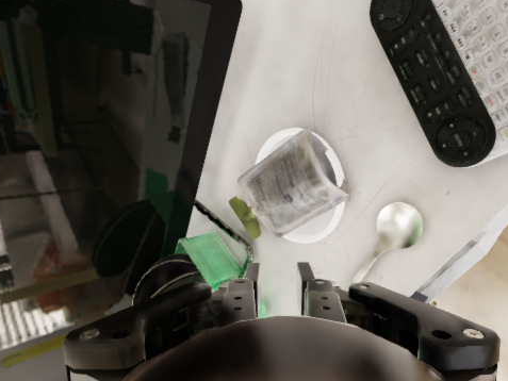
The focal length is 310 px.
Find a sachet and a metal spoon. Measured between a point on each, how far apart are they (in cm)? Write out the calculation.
Sachet: pixel (299, 194), depth ≈ 27.7 cm
Metal spoon: pixel (399, 232), depth ≈ 25.4 cm
Difference in the image plane ≈ 8.8 cm
Depth difference = 27.7 - 25.4 = 2.3 cm
Total distance = √(difference in the image plane² + depth difference²) = √(8.8² + 2.3²) = 9.1 cm
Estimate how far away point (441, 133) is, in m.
0.19
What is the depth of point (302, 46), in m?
0.28
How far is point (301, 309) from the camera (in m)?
0.15
